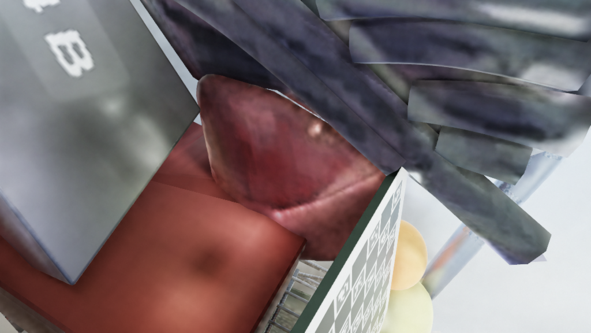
Given point (318, 239) and the checkerboard calibration board at pixel (366, 264), the farther one from the lens is point (318, 239).
As the crow flies, point (28, 166) to the checkerboard calibration board at pixel (366, 264) is 176 mm.
Looking through the camera, point (28, 166) is about 154 mm away.
The depth of point (271, 54) is 189 mm.
Seen from the camera, point (301, 247) lies at a depth of 255 mm.
